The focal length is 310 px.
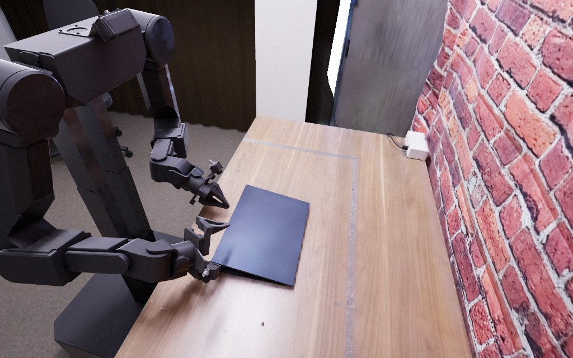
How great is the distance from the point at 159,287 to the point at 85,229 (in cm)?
153.6

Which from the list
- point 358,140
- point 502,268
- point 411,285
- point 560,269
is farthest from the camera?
point 358,140

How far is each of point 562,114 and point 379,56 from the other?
1813 mm

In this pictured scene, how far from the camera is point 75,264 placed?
2.113ft

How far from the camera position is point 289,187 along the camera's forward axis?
3.483 ft

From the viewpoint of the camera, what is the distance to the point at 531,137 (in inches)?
25.10

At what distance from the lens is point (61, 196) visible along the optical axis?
7.082ft

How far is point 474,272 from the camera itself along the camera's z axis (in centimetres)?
74.6

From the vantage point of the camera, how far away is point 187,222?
2.041m

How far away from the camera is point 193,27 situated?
92.94 inches

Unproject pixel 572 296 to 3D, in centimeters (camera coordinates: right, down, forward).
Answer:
(42.8, 17.6, 46.2)

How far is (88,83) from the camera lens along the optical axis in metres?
0.652

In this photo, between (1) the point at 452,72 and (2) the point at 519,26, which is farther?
(1) the point at 452,72

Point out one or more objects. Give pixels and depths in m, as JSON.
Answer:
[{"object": "closed laptop", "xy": [252, 249], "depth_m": 0.817}, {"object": "white power outlet box", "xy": [418, 147], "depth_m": 1.207}]

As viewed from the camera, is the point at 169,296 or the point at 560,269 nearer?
the point at 560,269

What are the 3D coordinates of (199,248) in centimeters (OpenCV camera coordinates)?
(-19.2, 15.4, 68.2)

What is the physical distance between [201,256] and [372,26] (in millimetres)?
2057

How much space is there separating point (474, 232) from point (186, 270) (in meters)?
0.711
